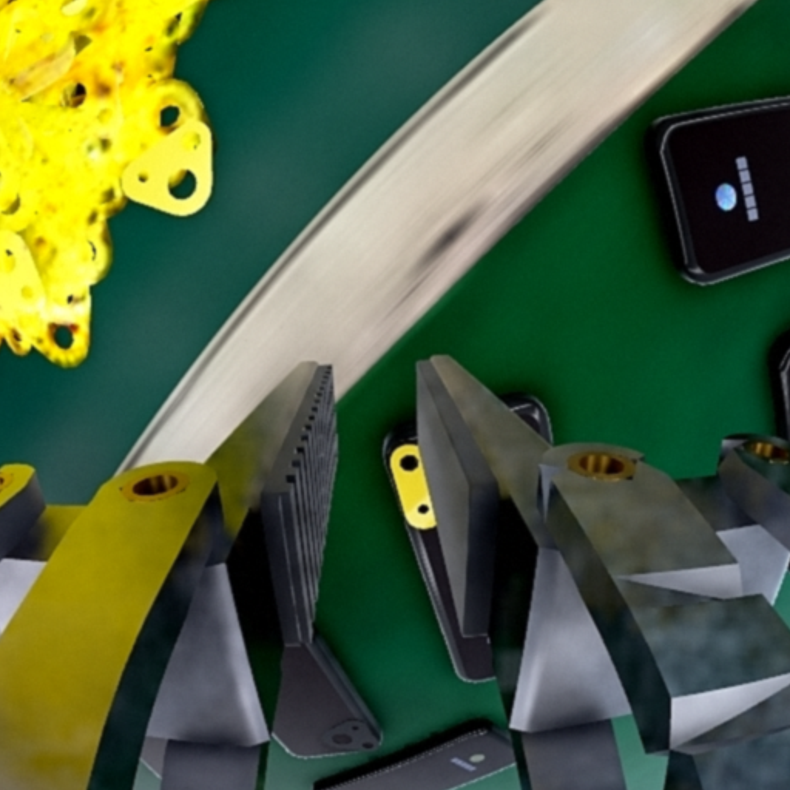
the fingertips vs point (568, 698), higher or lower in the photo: higher
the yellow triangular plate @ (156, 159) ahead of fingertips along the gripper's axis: 22mm
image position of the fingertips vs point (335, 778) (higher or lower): higher
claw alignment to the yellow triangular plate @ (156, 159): 55mm left and 61mm up
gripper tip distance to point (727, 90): 136mm
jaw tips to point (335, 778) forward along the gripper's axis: 50mm
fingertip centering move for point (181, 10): 49mm left and 101mm up
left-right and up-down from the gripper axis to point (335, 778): 20mm left and 215mm down
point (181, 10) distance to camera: 93mm
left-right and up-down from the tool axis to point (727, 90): 100mm right and 90mm up
